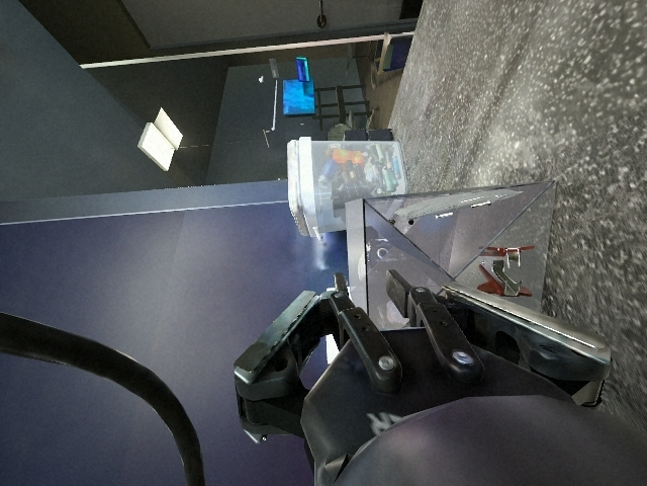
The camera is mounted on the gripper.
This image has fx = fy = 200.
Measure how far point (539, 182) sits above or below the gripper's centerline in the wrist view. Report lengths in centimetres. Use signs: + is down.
-8.2
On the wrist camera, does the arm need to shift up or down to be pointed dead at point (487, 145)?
up
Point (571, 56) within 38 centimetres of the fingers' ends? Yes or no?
yes
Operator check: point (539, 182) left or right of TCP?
right
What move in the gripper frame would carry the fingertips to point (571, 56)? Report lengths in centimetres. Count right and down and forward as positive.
[14.1, -16.7, 1.0]
